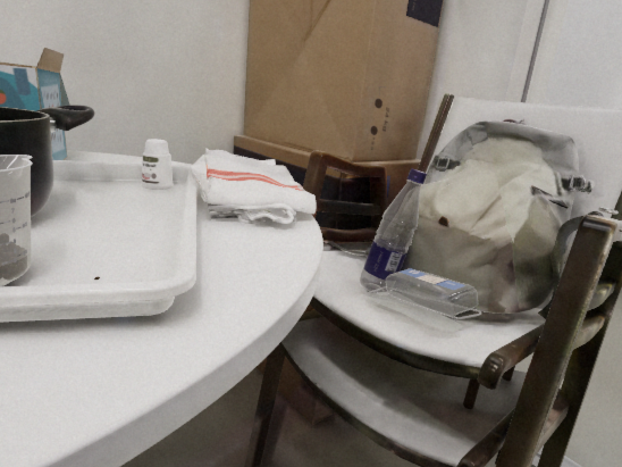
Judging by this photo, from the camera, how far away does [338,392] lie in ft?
2.39

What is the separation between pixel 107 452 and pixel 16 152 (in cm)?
31.0

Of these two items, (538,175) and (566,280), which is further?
(538,175)

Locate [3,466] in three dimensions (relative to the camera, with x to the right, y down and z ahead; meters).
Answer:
(-0.125, 0.095, 0.166)

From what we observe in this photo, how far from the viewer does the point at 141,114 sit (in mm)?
1167

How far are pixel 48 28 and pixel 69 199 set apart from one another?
0.73 meters

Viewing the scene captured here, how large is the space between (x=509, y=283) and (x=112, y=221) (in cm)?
59.5

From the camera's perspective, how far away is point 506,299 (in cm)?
67.4

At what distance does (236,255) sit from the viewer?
0.40m

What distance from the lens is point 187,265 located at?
0.950ft

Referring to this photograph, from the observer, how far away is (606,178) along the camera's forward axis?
0.79m

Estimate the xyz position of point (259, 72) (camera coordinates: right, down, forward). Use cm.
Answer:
(-16.3, -50.4, 125.9)

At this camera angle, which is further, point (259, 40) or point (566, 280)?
point (259, 40)

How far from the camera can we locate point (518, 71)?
1013mm

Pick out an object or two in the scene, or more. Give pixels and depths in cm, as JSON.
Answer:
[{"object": "white small bottle", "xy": [151, 180], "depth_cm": 59.6}, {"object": "clear food tub", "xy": [406, 298], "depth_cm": 66.8}, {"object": "white towel", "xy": [235, 183], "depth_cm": 50.0}, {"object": "empty water bottle", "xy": [393, 239], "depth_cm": 71.3}, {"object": "white cloth", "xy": [286, 218], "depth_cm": 49.4}]

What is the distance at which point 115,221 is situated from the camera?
1.476 ft

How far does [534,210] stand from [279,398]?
94.7 centimetres

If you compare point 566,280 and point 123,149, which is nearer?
point 566,280
